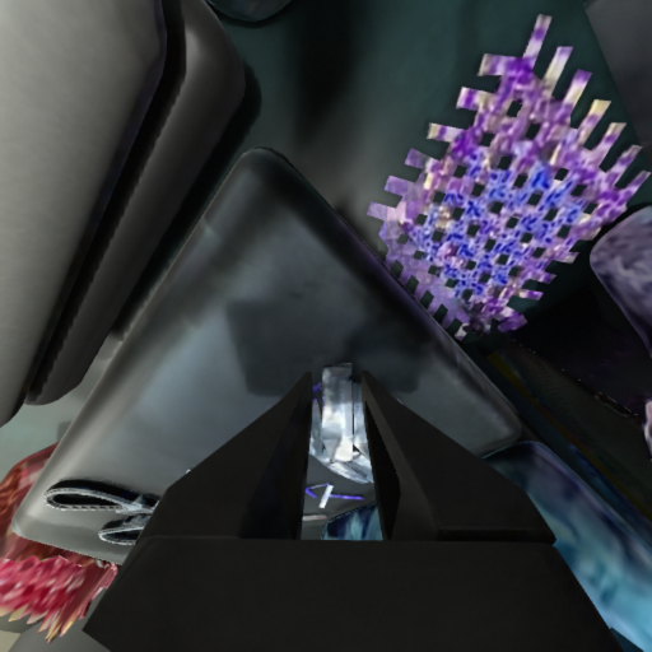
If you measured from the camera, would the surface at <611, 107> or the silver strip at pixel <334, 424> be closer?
silver strip at pixel <334, 424>
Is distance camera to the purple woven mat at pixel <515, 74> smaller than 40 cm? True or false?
true
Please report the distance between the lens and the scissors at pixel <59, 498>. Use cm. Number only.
20.7
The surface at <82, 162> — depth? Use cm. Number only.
12.3
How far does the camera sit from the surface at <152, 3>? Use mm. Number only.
106
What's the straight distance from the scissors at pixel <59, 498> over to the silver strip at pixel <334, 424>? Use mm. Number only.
279
